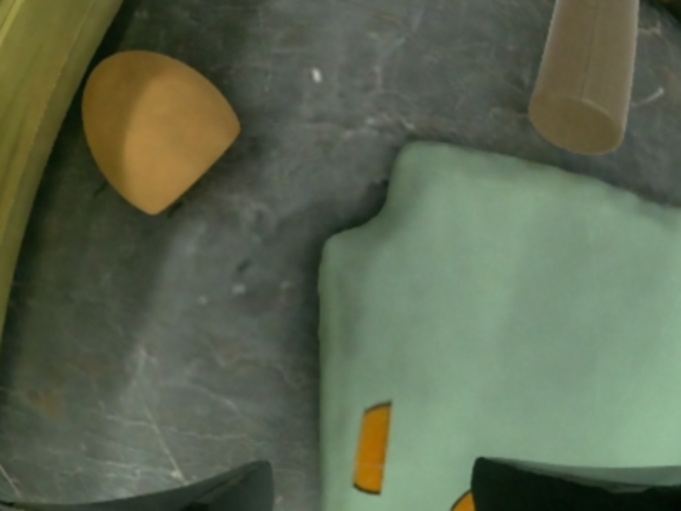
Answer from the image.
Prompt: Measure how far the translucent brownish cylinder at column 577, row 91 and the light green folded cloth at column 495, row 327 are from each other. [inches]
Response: 3 inches.

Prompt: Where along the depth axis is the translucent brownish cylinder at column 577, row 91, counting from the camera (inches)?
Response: 4 inches.

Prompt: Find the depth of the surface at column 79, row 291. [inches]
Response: 5 inches.

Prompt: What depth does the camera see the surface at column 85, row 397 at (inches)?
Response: 5 inches.

